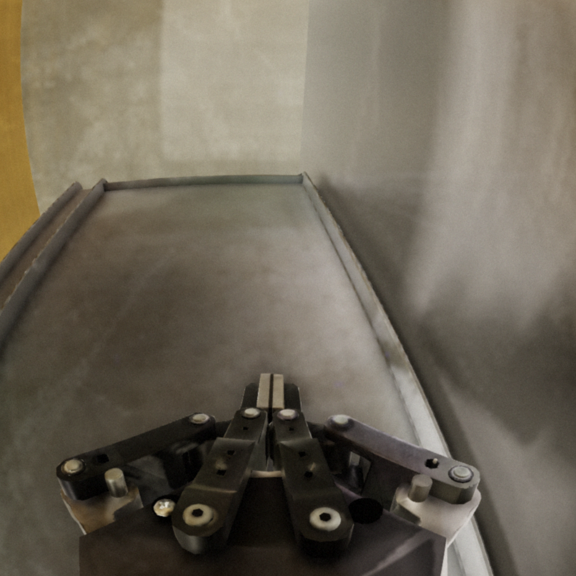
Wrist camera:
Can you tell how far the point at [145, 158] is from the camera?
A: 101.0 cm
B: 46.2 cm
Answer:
B: 46.2 cm
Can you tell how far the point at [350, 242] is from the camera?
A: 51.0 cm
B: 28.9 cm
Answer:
B: 28.9 cm
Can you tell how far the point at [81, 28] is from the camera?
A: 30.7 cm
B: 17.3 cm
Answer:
A: 30.7 cm
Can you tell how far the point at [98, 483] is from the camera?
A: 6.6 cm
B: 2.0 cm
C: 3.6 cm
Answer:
A: 6.6 cm
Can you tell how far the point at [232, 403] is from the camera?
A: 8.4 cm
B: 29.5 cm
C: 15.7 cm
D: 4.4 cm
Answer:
C: 15.7 cm
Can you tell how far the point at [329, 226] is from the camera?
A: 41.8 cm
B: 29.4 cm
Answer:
B: 29.4 cm
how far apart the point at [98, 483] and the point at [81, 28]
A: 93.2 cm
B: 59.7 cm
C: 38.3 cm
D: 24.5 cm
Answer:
B: 59.7 cm
